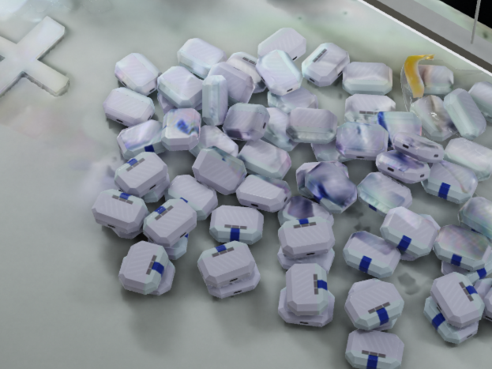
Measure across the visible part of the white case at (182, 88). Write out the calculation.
True span ~ 5.8 cm
Edges: (163, 73), (200, 103)
Apparent span = sqrt((200 - 163)**2 + (103 - 73)**2) = 48 px
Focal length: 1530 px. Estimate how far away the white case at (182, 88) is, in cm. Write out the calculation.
Depth = focal length * true span / apparent span = 1530 * 5.8 / 48 = 184.9 cm
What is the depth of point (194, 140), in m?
1.76
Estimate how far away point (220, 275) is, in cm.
164.4
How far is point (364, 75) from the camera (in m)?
1.82
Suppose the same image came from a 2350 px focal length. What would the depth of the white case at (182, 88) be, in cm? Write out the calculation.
Depth = focal length * true span / apparent span = 2350 * 5.8 / 48 = 284.0 cm
